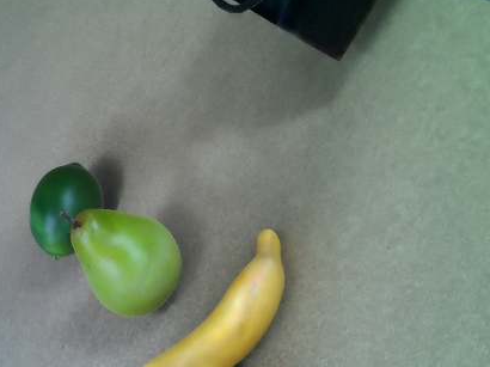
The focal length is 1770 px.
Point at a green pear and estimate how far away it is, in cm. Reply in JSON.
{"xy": [121, 246], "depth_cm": 130.7}
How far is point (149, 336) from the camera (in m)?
1.338
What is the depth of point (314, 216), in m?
1.255
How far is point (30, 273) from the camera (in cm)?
149.6
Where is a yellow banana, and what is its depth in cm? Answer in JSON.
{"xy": [249, 292], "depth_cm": 122.2}
